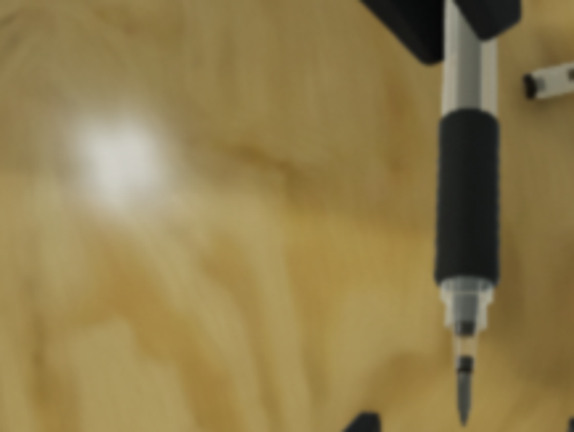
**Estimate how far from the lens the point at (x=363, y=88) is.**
The depth is 255 millimetres.

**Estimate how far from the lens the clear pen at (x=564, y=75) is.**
The depth is 226 millimetres.

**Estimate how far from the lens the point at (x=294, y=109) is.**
The depth is 258 millimetres.

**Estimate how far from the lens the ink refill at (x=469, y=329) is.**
The depth is 104 millimetres.

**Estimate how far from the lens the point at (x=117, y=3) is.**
The depth is 295 millimetres.

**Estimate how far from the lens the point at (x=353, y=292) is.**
The depth is 227 millimetres.

